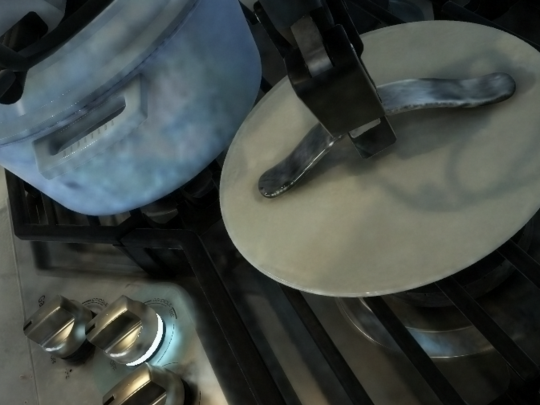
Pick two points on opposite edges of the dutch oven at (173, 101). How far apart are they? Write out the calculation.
Actual size ≈ 19.6 cm
Opposite edges: (35, 187), (258, 50)
Size in the image = √((258 − 35)² + (187 − 50)²) = 262 px
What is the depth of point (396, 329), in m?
0.322
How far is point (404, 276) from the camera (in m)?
0.302
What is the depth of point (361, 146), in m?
0.337
